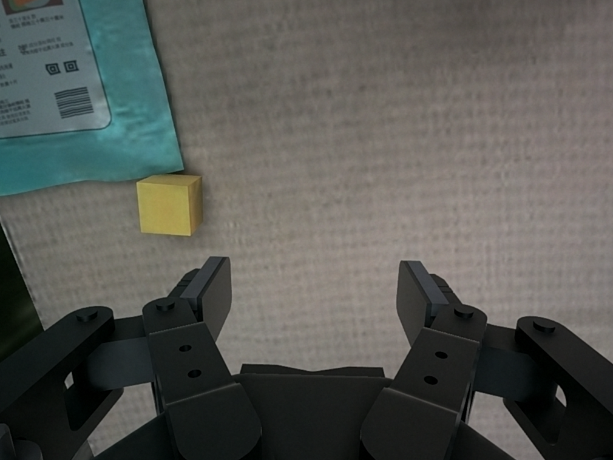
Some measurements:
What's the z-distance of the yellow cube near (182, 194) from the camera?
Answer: About 26.5 cm from the camera.
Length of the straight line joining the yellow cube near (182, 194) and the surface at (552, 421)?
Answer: That's roughly 23.1 cm.
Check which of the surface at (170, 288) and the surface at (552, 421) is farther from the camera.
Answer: Probably the surface at (170, 288).
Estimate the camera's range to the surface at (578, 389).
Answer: It's 8.1 cm away.
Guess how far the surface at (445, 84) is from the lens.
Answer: About 27.4 cm.
